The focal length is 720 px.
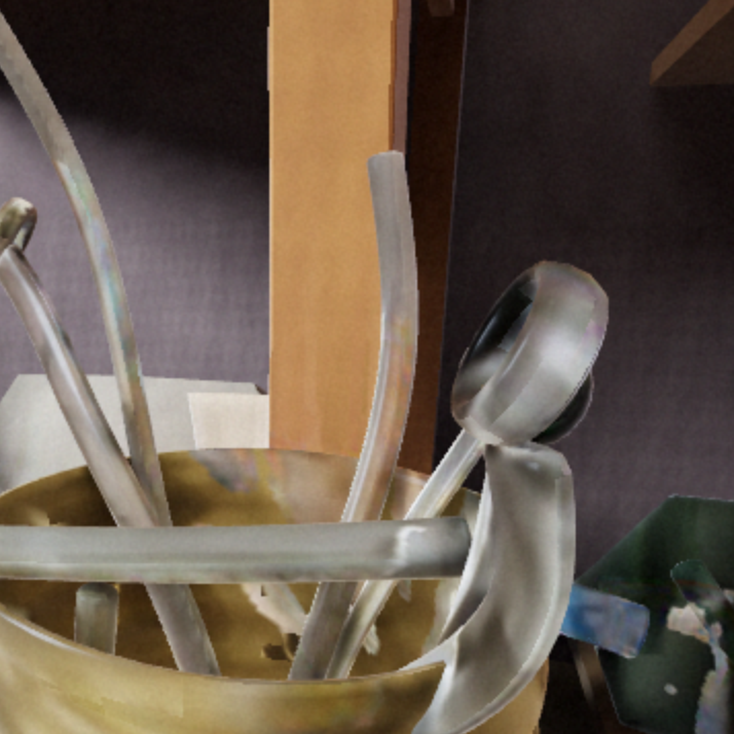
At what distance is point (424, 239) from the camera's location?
75.6 cm

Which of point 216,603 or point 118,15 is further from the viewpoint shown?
point 118,15

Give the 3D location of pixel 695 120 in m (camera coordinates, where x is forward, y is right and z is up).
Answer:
(0.758, 0.309, 0.235)

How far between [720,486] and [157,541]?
823 millimetres

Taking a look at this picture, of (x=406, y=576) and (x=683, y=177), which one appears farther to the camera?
(x=683, y=177)

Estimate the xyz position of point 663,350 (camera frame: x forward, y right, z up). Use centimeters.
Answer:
(79.8, 29.8, 1.5)

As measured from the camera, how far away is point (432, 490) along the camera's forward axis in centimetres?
13.8

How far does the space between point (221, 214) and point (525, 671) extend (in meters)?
0.825

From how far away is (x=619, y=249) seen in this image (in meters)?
0.788

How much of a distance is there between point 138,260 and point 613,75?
556 mm

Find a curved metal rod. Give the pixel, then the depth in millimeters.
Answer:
(391, 397), 150 millimeters

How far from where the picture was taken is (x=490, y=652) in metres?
0.074

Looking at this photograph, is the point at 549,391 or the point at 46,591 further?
the point at 46,591

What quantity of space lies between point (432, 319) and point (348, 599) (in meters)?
0.633

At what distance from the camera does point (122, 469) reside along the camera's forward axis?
0.134m

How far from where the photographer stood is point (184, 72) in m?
0.824

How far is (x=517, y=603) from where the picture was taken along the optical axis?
2.76 inches

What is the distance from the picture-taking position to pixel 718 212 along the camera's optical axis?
2.522 feet
